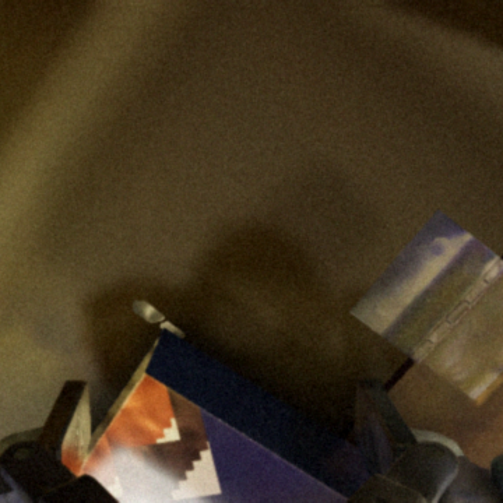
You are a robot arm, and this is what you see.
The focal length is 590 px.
Determine if the spot at pixel (49, 175) is positioned left of the end effector. -> Yep
Homework: in the wrist camera image, how far above or below the gripper axis is the spot at pixel (49, 175)? (in centimetres) Use a full sentence. -> The gripper-frame vertical offset from the gripper line to the spot at pixel (49, 175) comes out to 7.2 cm up.
If the hand keeps moving straight where it points, how far until the fingertips are level with the spot at pixel (49, 175)? (in centimetres) Use a full sentence. -> The fingertips would come level with the spot at pixel (49, 175) after a forward move of 1.1 cm.
